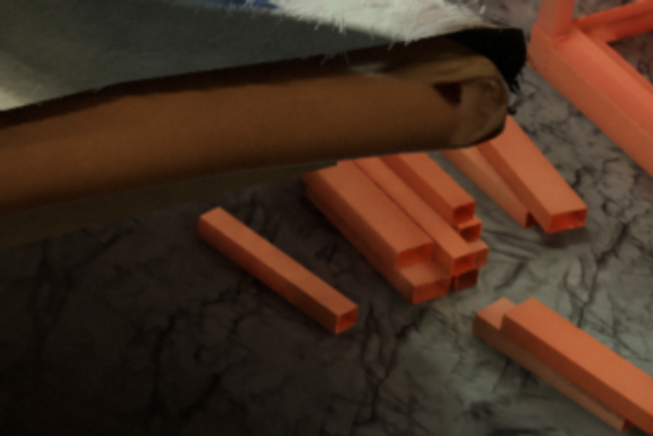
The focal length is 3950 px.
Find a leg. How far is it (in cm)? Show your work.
Pixel: (329, 311)
Edge pixels: (201, 215), (353, 325)
Size in pixels = sqrt((353 - 201)**2 + (325 - 215)**2) = 188 px
Real size ~ 15.8 cm
Depth = focal length * real size / size in pixels = 3950 * 15.8 / 188 = 332.0 cm
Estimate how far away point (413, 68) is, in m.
2.726
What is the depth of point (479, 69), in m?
2.737
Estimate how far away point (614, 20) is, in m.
3.483
